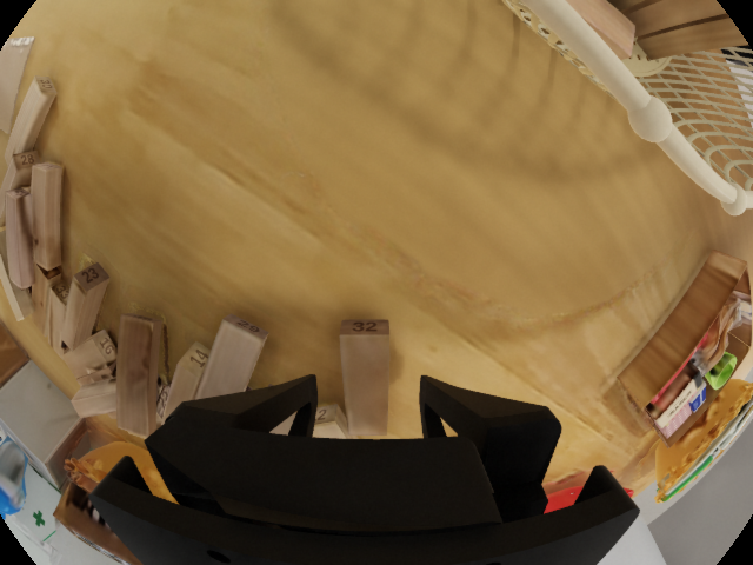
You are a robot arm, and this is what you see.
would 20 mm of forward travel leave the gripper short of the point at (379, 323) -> no
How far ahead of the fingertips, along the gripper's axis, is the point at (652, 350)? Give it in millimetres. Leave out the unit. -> 11
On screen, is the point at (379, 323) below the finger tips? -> no
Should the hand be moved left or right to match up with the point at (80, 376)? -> left
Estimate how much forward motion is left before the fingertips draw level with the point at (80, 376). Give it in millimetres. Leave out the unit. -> 6
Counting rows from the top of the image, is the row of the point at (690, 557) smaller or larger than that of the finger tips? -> larger
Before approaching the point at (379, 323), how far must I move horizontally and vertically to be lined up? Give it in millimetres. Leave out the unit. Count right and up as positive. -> 5, 29
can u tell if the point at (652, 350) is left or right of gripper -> right
